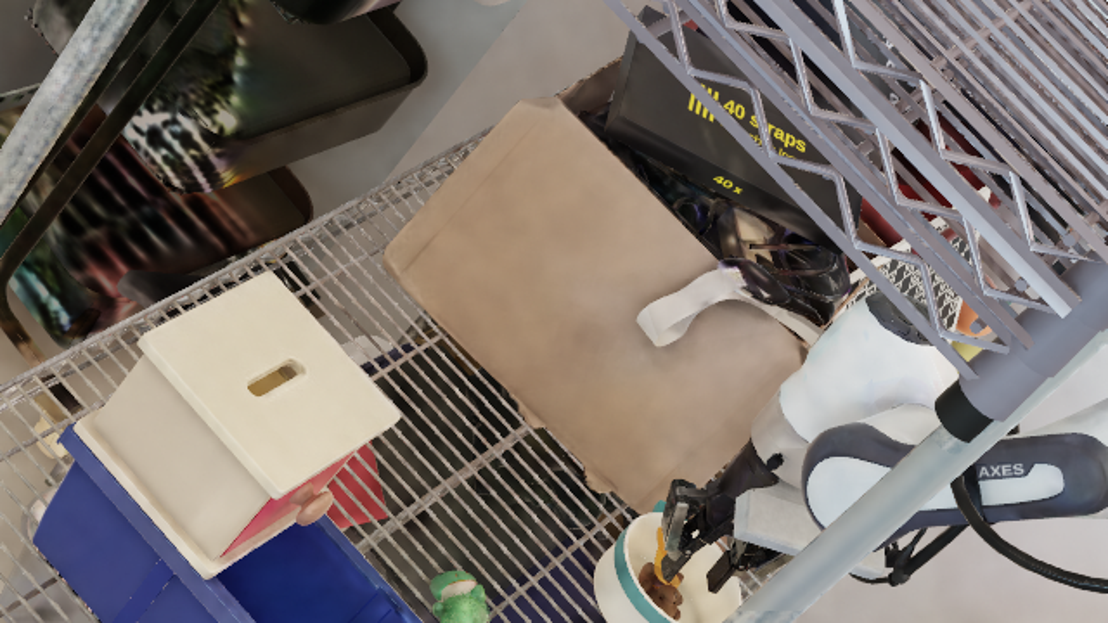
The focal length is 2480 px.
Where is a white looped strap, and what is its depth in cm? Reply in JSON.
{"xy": [672, 308], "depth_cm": 221.6}
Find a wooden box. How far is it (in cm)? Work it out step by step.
Location: (225, 417)
Endpoints: (141, 507), (331, 337)
Apparent size = √((331 - 141)² + (507 - 337)²) = 255 px
Real size ≈ 18.5 cm
Distance = focal length · real size / apparent size = 2480 · 18.5 / 255 = 179.9 cm
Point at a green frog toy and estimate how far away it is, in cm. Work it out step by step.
Location: (470, 606)
Endpoints: (434, 597), (484, 597)
Apparent size = 484 - 434 = 50 px
Real size ≈ 4.2 cm
Distance = focal length · real size / apparent size = 2480 · 4.2 / 50 = 208.3 cm
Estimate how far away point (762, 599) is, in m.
1.32
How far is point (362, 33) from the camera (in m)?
2.95
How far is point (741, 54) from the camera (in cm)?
120.2
